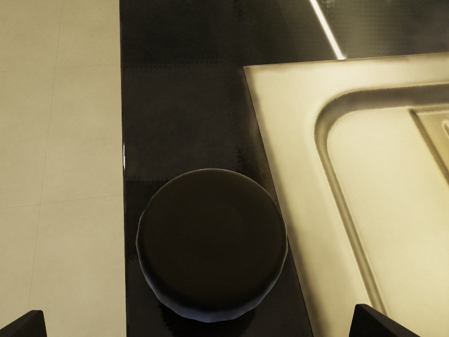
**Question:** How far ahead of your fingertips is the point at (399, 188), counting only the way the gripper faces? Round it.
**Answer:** roughly 4 inches

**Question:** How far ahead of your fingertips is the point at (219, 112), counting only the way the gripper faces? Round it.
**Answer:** roughly 5 inches

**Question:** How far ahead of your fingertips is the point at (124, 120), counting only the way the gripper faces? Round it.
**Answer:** roughly 5 inches

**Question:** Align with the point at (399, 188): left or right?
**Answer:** right

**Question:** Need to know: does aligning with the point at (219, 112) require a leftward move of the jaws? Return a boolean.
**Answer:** false

